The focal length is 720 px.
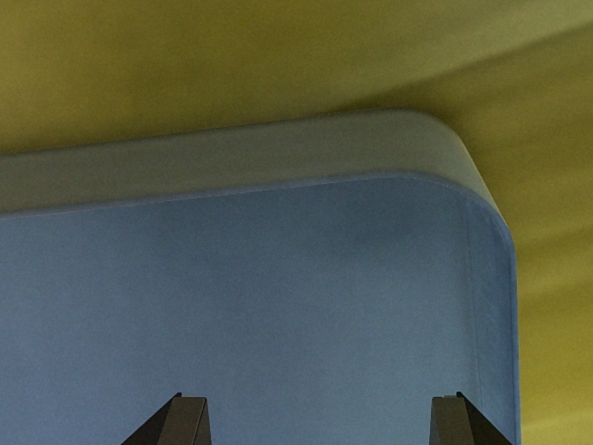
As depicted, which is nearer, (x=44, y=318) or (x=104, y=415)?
(x=44, y=318)

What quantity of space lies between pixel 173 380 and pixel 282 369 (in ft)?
0.125

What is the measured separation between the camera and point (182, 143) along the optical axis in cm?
17.7

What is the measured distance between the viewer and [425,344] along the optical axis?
0.222 m

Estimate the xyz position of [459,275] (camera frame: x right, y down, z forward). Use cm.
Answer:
(4.7, 1.5, 20.4)

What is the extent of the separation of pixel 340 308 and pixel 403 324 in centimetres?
2.0

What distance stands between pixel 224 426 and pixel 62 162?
0.120 meters

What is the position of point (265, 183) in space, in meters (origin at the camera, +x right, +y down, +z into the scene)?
(-0.006, -0.008, 0.145)

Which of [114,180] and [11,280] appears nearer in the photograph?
[114,180]

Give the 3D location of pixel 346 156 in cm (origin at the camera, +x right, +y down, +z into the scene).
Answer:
(1.0, -1.4, 15.0)

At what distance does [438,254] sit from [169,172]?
8.1 centimetres

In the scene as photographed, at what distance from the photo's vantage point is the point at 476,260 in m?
0.190

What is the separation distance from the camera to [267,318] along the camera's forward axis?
0.728ft

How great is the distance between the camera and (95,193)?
0.157m

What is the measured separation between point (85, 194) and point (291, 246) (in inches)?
2.55

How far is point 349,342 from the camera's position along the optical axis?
0.737 feet

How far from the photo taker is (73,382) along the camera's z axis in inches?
9.82

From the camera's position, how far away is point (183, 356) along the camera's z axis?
0.236 meters

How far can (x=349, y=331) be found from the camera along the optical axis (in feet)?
0.728

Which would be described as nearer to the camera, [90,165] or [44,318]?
[90,165]

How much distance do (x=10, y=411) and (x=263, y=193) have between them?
0.452 feet

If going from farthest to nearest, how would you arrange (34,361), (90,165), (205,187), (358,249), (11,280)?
1. (34,361)
2. (11,280)
3. (358,249)
4. (90,165)
5. (205,187)

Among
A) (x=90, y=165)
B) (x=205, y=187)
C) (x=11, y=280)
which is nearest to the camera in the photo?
(x=205, y=187)
